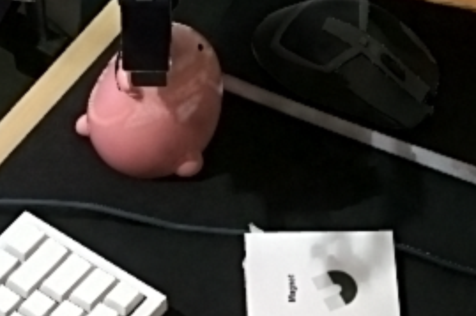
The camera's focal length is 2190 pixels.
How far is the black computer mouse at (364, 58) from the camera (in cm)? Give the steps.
Real span: about 12.2 cm
Edge pixels: (261, 23), (437, 84)
Span in the image = sqrt((437 - 261)^2 + (84 - 23)^2) = 186 px
Depth = focal length * real span / span in the image = 2190 * 12.2 / 186 = 143.6 cm
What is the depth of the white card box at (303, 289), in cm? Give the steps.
Real span: about 9.3 cm
Edge pixels: (246, 293), (396, 284)
Span in the image = sqrt((396 - 246)^2 + (293 - 284)^2) = 150 px
Depth = focal length * real span / span in the image = 2190 * 9.3 / 150 = 135.8 cm
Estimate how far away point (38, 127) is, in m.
1.424
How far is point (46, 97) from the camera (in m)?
1.444
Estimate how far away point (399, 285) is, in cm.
136.0
